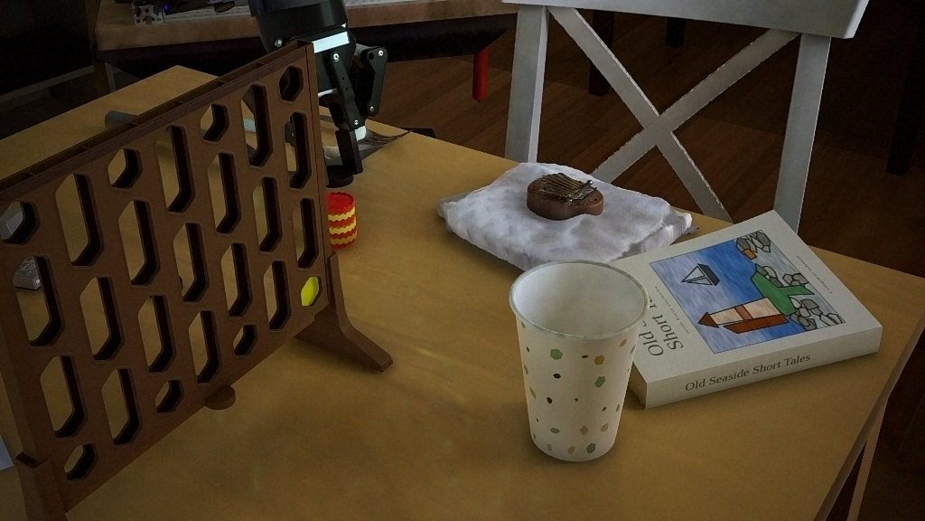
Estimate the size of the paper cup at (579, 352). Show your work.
Real span ≈ 13.3 cm
Edges: (579, 259), (579, 461)
Apparent span = 461 - 259 = 202 px
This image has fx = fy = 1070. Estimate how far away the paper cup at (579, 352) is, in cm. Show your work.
Distance = focal length · real span / apparent span = 1070 · 13.3 / 202 = 70.5 cm
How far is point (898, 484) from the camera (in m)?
1.743
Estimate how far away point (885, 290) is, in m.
0.881
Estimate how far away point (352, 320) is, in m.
0.851
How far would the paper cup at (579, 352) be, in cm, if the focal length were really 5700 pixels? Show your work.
Distance = focal length · real span / apparent span = 5700 · 13.3 / 202 = 375.3 cm
